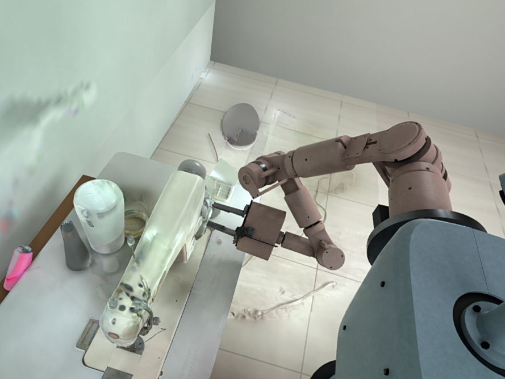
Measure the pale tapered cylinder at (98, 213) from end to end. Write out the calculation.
Physical size ≈ 20.3 cm
Endpoints: (98, 179), (98, 252)
Size in pixels = 252 − 179 = 73 px
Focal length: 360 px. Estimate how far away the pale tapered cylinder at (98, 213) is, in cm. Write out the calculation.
Depth = focal length × physical size / size in pixels = 360 × 20.3 / 73 = 100.1 cm
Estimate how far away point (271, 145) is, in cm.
264.1
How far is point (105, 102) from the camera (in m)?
1.576
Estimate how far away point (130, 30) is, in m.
1.625
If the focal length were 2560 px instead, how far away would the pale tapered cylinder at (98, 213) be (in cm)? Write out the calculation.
Depth = focal length × physical size / size in pixels = 2560 × 20.3 / 73 = 711.9 cm
